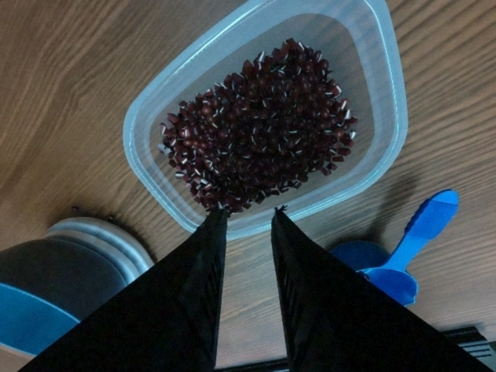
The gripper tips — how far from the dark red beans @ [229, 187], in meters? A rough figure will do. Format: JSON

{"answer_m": 0.06}

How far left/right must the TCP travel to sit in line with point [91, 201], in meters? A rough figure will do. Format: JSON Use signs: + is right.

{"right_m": -0.21}

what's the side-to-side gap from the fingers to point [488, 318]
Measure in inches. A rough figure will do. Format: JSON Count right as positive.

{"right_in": 15}

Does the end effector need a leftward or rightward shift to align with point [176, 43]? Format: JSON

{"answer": "left"}

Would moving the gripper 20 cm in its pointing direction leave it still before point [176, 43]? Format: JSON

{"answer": false}

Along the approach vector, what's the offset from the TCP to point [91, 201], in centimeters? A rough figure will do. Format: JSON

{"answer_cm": 10}

